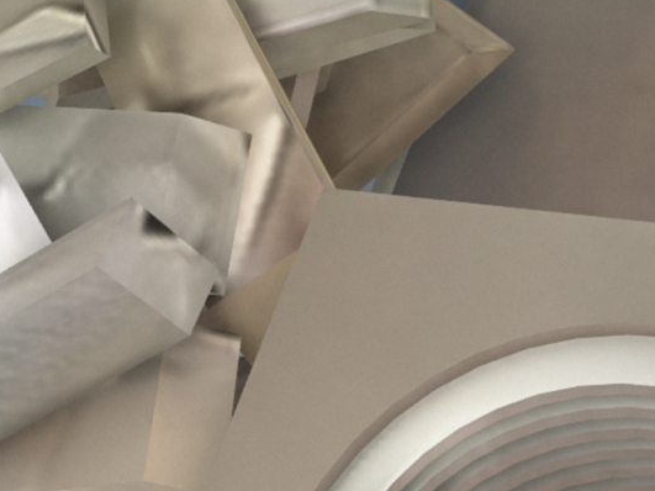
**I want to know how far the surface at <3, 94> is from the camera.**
Roughly 27.6 cm.

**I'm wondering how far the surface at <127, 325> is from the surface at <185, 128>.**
Roughly 4.1 cm.

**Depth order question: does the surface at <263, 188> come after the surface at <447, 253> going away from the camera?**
Yes.

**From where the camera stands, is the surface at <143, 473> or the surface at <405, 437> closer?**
The surface at <405, 437>.

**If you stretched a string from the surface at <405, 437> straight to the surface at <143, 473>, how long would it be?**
Roughly 6.5 cm.

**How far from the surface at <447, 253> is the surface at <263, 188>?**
Roughly 6.6 cm.

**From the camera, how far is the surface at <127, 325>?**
Roughly 26.1 cm.

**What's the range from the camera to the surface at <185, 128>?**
Roughly 27.8 cm.

